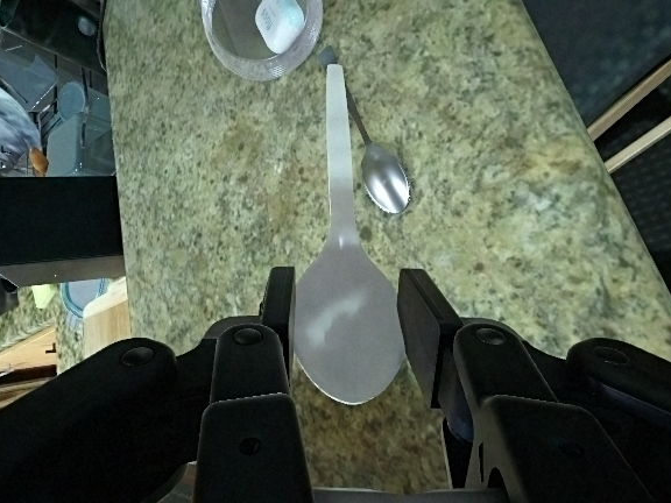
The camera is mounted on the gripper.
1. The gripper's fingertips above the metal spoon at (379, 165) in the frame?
No.
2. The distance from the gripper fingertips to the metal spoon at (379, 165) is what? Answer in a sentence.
Measured from the fingertips, the metal spoon at (379, 165) is 18.5 cm away.
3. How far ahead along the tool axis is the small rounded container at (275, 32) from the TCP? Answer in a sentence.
The gripper's remaining advance to be level with the small rounded container is 27.7 cm.
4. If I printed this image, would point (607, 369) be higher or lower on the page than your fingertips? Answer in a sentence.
In the image, point (607, 369) appears lower than the fingertips.
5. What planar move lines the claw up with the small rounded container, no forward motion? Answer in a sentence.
The horizontal and vertical correction to target the small rounded container is 4.6 cm to the left and 13.6 cm up.
